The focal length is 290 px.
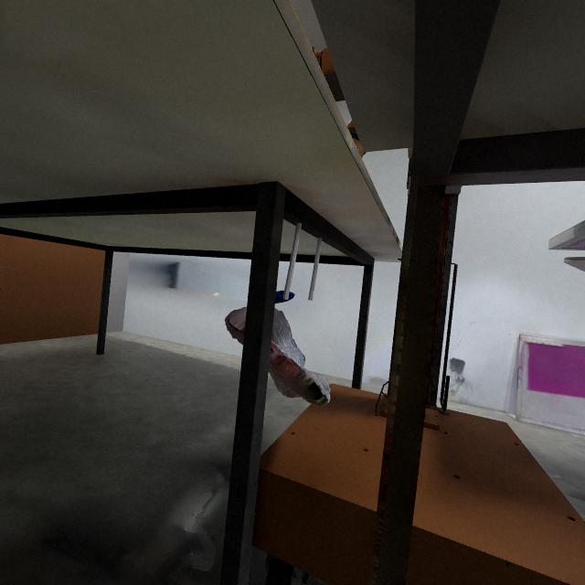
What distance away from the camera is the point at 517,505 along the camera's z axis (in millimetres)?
530

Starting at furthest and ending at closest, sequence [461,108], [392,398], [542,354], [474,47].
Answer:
[542,354] → [392,398] → [461,108] → [474,47]

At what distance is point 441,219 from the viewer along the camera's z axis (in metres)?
0.339

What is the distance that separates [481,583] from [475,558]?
0.034 metres

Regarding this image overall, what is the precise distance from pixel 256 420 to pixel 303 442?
216 millimetres

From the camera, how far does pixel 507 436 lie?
82.0cm

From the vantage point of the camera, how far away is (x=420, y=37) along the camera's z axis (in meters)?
0.154

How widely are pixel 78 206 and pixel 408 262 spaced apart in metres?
0.869

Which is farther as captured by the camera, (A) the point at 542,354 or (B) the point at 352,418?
(A) the point at 542,354

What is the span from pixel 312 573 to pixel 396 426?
392 millimetres

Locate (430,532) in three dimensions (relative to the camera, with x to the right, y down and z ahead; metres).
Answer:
(0.216, 0.374, 0.449)

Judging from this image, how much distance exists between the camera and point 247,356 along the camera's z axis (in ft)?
1.722

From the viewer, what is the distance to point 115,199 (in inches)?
28.07

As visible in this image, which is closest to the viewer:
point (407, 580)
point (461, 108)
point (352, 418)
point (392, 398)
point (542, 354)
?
point (461, 108)

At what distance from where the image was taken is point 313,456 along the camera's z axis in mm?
623

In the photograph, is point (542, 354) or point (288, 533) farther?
point (542, 354)

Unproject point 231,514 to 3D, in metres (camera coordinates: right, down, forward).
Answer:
(-0.111, 0.407, 0.528)

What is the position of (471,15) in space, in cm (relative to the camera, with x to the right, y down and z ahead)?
(8.6, -13.4, 13.9)

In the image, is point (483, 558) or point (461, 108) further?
point (483, 558)

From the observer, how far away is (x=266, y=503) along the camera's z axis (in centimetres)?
55.7

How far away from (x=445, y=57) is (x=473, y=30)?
18 mm

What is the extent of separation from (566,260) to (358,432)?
3.399 feet

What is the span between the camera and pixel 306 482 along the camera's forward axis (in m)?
0.537
